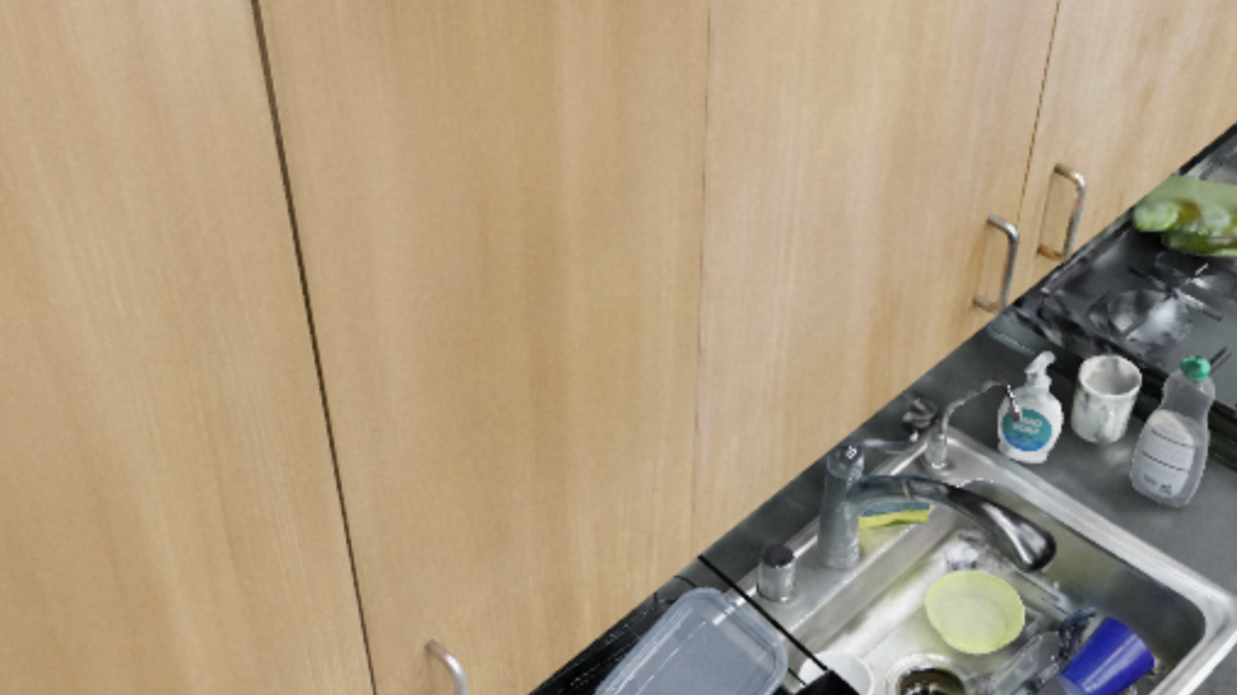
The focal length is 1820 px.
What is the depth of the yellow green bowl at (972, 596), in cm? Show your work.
True size ≈ 11.8 cm
Opposite edges: (941, 578), (1007, 643)
Size in pixels = √((1007 - 941)² + (643 - 578)²) = 93 px
Depth = focal length · true size / size in pixels = 1820 · 11.8 / 93 = 230.9 cm
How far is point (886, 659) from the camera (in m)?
2.31
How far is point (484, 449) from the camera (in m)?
1.26
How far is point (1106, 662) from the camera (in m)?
2.17
